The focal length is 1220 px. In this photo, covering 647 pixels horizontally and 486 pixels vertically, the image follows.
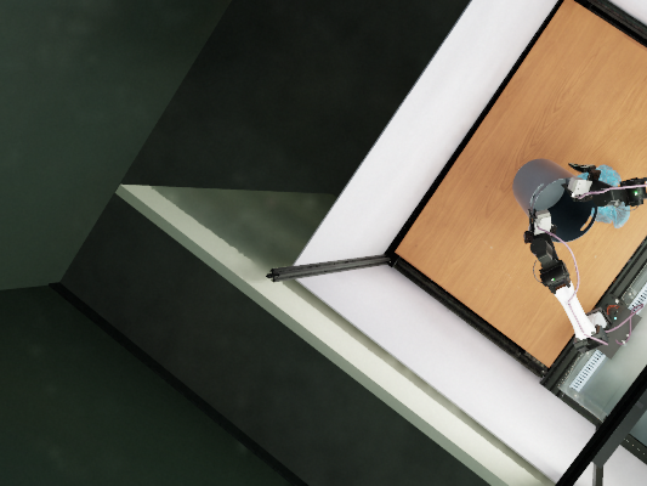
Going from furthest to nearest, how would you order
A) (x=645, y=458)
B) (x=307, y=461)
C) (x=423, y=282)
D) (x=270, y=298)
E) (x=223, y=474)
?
(x=307, y=461), (x=223, y=474), (x=423, y=282), (x=645, y=458), (x=270, y=298)

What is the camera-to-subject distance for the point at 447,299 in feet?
14.836

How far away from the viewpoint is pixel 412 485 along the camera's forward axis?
533.4 centimetres

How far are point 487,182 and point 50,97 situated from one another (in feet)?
5.722

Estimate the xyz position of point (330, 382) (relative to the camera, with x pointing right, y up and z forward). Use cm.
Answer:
(3.3, -62.0, 544.8)

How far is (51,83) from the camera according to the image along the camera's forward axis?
15.568ft

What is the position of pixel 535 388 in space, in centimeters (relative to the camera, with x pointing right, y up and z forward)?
(74.6, -51.0, 428.1)

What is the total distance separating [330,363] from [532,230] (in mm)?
1739

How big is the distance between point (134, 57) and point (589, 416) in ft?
7.806

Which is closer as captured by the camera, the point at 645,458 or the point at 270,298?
the point at 270,298

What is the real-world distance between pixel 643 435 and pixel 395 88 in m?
1.894

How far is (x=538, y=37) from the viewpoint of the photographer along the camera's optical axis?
4.378m

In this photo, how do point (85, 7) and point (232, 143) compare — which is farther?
point (232, 143)

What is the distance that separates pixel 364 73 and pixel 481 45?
1.540 m

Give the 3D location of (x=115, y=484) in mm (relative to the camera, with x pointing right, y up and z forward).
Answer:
(-767, -891, 4524)

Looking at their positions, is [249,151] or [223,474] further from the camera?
[249,151]

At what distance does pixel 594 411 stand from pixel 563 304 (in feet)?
2.103

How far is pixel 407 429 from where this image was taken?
533.5 cm

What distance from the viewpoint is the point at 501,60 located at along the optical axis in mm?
4206

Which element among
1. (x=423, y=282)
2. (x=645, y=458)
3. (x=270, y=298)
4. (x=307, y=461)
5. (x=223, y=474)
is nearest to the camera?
(x=270, y=298)

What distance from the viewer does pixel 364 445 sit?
540.2 cm

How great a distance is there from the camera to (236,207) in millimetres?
4194

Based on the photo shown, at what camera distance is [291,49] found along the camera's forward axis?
5.473 meters
